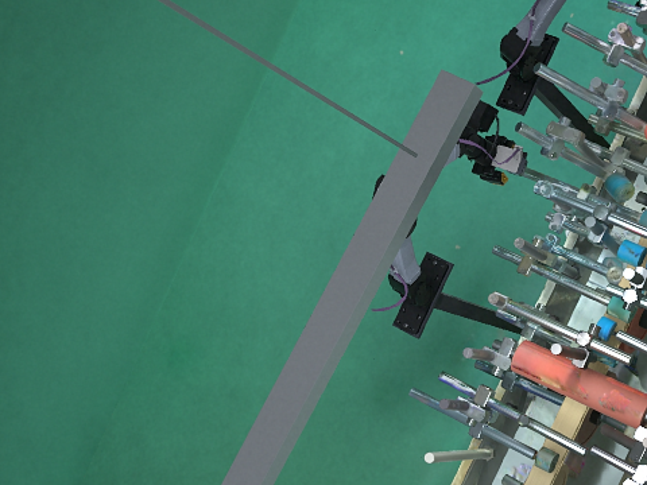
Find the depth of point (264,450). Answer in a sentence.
That's 1.57 metres.

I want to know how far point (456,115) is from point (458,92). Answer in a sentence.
I get 0.03 metres.

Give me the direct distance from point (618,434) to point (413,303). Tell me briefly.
Just about 0.59 metres.

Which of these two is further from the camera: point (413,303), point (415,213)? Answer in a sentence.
Point (413,303) is deeper.

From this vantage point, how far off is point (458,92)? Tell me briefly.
About 1.52 metres from the camera.

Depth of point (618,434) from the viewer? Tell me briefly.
Somewhere near 2.31 metres.

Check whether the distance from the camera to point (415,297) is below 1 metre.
No.

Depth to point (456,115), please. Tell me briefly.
Maybe 1.52 metres.

